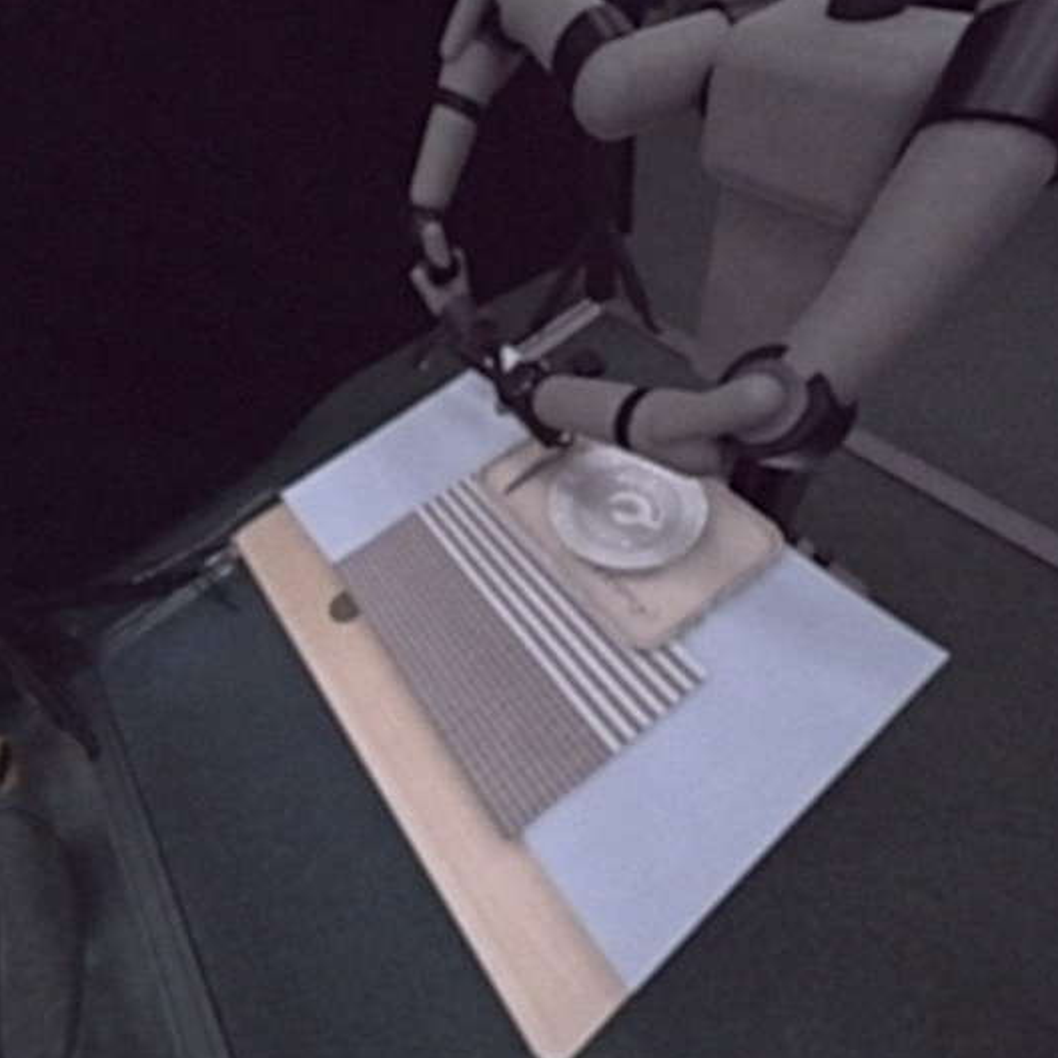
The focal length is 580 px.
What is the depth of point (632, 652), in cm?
71.3
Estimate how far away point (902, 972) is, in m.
0.977
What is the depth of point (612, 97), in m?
0.562
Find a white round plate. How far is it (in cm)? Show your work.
Location: (650, 517)
Edge pixels: (553, 484), (695, 540)
Apparent size = sqrt((695 - 553)^2 + (540 - 484)^2) = 153 px
Physical size ≈ 20.6 cm
Depth = focal length * physical size / apparent size = 580 * 20.6 / 153 = 78.1 cm
